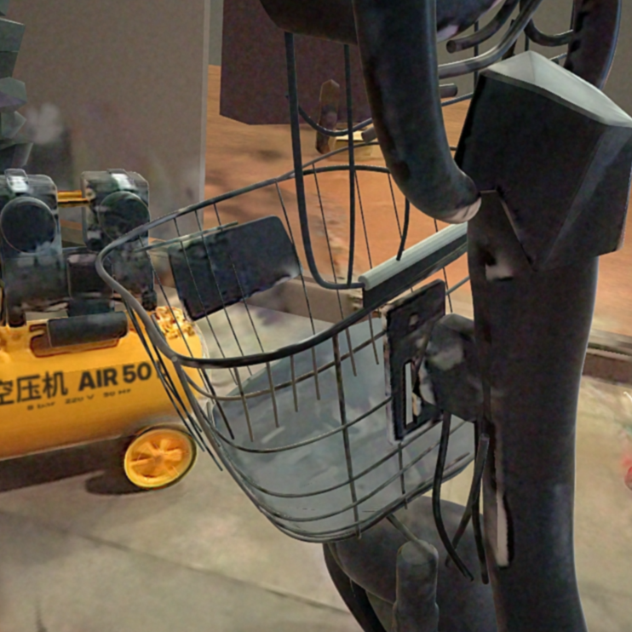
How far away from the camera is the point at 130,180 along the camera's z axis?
1108 millimetres

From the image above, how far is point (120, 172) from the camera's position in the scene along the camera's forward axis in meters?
1.14

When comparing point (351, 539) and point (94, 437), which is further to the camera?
point (94, 437)

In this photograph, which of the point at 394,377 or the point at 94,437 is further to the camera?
the point at 94,437

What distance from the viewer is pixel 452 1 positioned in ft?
0.70

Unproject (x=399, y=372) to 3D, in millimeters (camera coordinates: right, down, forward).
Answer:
(56, 38, 428)

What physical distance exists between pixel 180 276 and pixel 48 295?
1.947 feet

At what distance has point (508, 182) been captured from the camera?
0.25 metres

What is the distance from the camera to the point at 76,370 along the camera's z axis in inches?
45.08

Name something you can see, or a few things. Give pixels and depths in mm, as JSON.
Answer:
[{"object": "scooter", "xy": [557, 127], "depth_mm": 234}]

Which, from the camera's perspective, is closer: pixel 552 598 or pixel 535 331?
pixel 535 331

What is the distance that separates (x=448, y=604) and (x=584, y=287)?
391 mm

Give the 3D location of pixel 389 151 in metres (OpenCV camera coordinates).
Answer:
(0.023, -0.051, 0.197)

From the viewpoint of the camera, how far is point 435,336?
1.334ft

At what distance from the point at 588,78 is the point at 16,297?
1.02 m

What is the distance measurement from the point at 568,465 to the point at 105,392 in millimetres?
937

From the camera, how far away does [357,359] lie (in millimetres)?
696

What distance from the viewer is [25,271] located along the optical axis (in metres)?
1.09
